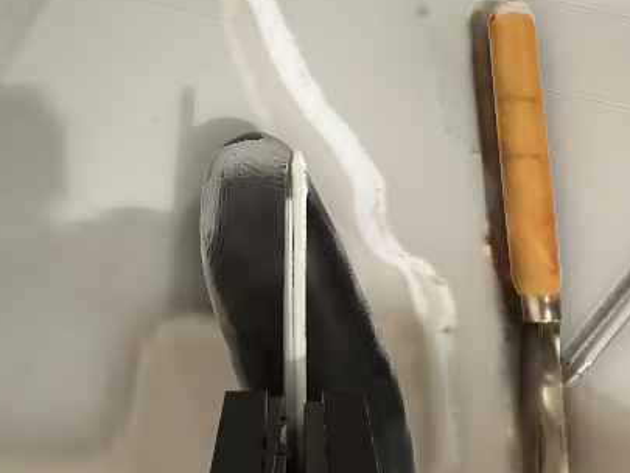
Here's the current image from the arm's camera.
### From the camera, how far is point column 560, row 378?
174 mm.

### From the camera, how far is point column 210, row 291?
167 mm.

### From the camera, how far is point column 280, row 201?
162 mm.

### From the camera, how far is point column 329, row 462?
91 mm.

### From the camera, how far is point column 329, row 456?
92 mm.

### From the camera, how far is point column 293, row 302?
116 mm.

